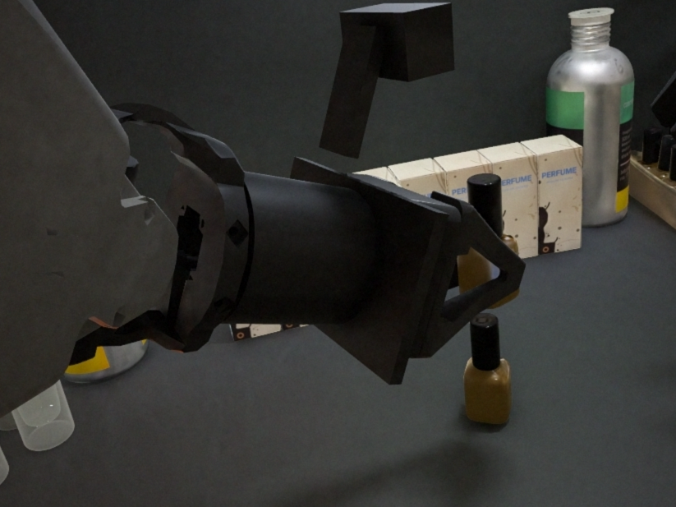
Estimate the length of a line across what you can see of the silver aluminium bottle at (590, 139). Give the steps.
Real size ≈ 17.1 cm
Opposite edges: (590, 25), (590, 226)
Apparent size = 226 - 25 = 201 px
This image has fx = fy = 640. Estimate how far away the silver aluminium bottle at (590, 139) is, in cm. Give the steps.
Depth = focal length × real size / apparent size = 640 × 17.1 / 201 = 54.4 cm
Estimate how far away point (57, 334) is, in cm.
14.0
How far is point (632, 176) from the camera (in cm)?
59.9
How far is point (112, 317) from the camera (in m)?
0.167
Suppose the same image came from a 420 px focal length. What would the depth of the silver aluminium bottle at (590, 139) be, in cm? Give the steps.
Depth = focal length × real size / apparent size = 420 × 17.1 / 201 = 35.7 cm
